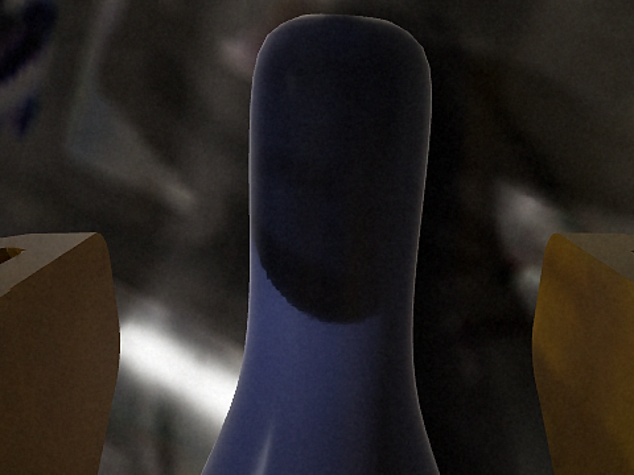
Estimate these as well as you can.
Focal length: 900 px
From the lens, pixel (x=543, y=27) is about 9.9 cm away.
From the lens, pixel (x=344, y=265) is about 9.1 cm away.
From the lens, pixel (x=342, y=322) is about 9.2 cm away.
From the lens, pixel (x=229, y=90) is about 11.3 cm away.
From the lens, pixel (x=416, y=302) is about 11.2 cm away.
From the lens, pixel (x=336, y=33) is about 8.9 cm away.
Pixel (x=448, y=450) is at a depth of 11.6 cm.
